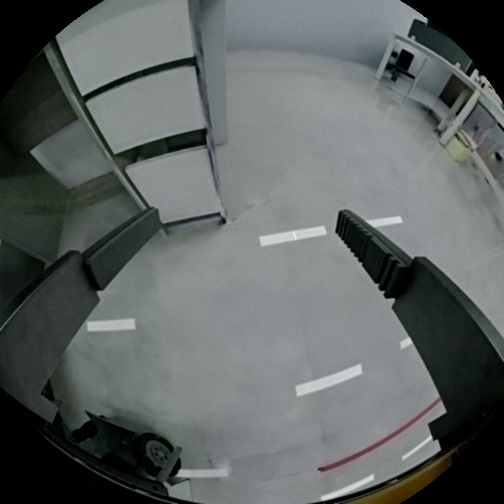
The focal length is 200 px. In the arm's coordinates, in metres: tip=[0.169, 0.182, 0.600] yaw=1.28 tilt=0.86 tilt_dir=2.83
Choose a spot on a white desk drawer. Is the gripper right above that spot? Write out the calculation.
White desk drawer: pixel (163, 44)
Where the gripper would land: (245, 307)
Gap right in the picture ≈ -0.131 m
Gap up in the picture ≈ 0.277 m
Picture right, in the arm's axes = (cos(yaw), sin(yaw)) = (cos(1.28), sin(1.28)) = (0.287, 0.958)
Picture up, in the arm's axes = (-sin(yaw), cos(yaw)) = (-0.958, 0.287)
Move = gap right · picture right + gap up · picture up = -0.131 · (0.287, 0.958) + 0.277 · (-0.958, 0.287) = (-0.303, -0.046) m
Goal = tip + move = (0.169, 0.182) + (-0.303, -0.046) = (-0.134, 0.136) m
Distance to move = √((-0.303)² + (-0.046)²) = 0.306 m
Lined up (within 0.02 m)? 0.306 ≥ 0.02, so no
